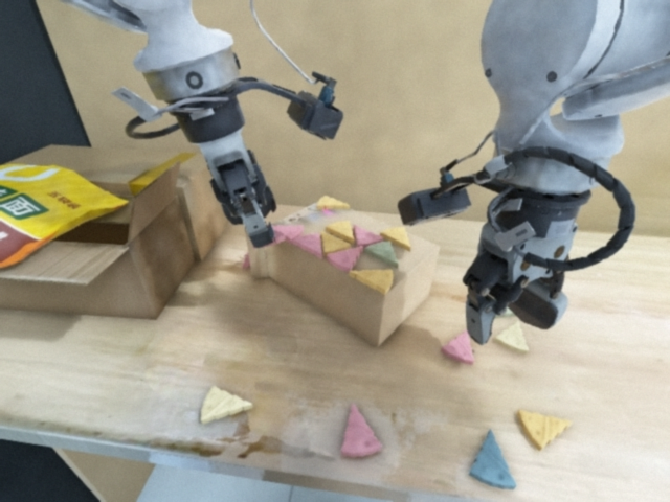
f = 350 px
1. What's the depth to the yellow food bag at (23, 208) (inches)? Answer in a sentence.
Relative to the camera, the yellow food bag at (23, 208) sits at a depth of 15.2 inches.
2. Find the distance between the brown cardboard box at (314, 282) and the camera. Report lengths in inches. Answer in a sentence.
The brown cardboard box at (314, 282) lies at roughly 18.1 inches from the camera.
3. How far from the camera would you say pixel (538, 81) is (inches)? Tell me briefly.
Looking through the camera, pixel (538, 81) is about 7.9 inches away.
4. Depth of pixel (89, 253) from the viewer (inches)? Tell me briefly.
The depth of pixel (89, 253) is 14.8 inches.
